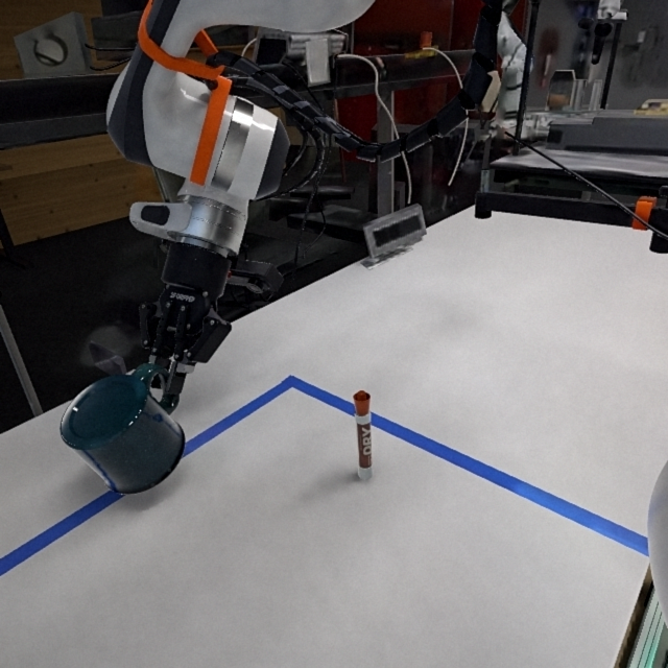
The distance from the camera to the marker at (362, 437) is 57.3 centimeters.
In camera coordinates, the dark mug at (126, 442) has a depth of 51.1 centimeters.
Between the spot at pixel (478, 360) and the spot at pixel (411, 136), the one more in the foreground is the spot at pixel (411, 136).
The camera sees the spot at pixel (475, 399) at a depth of 73.2 centimeters.
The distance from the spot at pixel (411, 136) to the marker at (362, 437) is 33.0 centimeters.
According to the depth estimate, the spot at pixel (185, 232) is 58.1 centimeters from the camera.
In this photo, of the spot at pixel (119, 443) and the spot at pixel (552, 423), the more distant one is the spot at pixel (552, 423).
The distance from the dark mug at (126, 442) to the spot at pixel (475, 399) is 47.1 centimeters.
